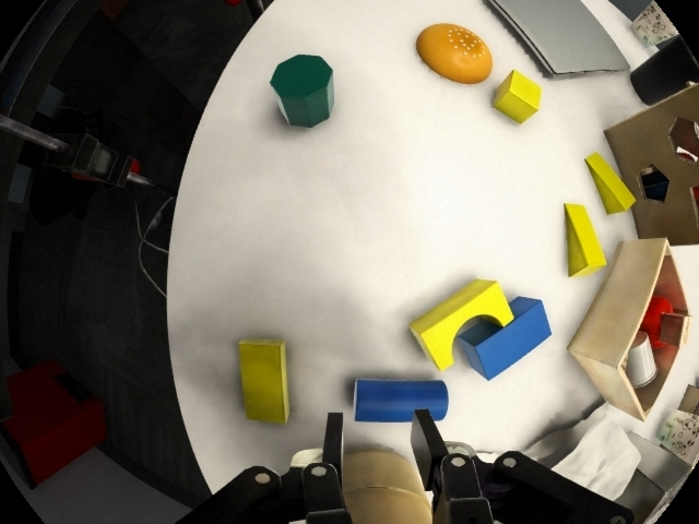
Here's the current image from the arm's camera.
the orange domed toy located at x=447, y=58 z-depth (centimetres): 17.2
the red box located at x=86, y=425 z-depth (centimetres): 71.5
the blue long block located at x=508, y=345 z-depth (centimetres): 15.6
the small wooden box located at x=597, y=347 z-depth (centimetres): 15.3
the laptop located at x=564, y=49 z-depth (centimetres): 16.9
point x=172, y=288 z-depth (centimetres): 18.3
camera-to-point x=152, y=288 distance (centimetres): 86.7
